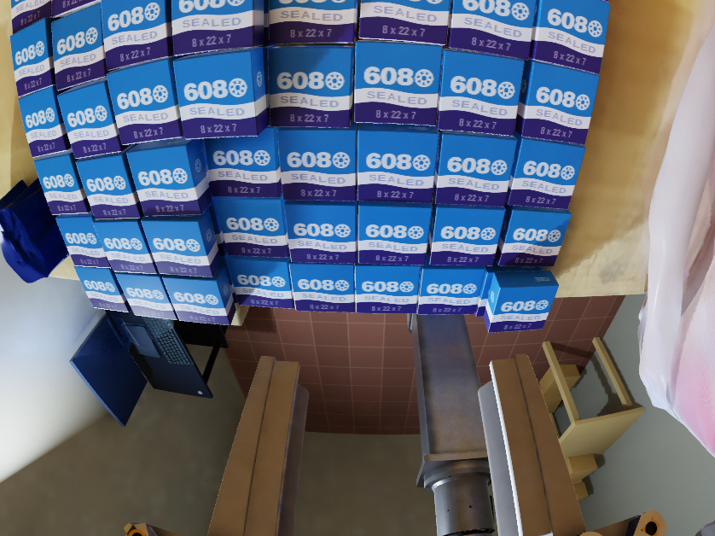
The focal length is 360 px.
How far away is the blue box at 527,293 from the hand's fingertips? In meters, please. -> 0.103 m
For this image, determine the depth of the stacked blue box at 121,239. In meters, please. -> 0.164 m
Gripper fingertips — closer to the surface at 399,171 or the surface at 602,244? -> the surface at 399,171
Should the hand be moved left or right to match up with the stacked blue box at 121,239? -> left
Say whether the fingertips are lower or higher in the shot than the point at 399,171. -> lower
